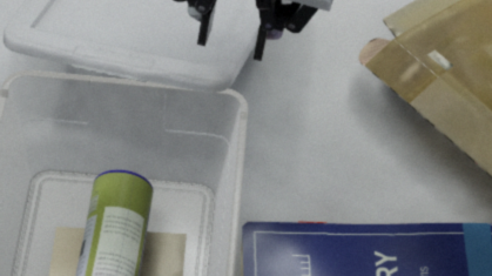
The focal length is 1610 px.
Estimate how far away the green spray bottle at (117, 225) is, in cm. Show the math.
Actual size ≈ 4.9 cm
Endpoints: (87, 220), (146, 231)
Apparent size = sqrt((146 - 87)^2 + (231 - 220)^2) = 60 px
Depth = focal length * actual size / apparent size = 1610 * 4.9 / 60 = 131.5 cm
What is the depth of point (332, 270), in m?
1.303
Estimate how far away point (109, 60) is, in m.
1.317
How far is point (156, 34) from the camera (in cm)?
136.7
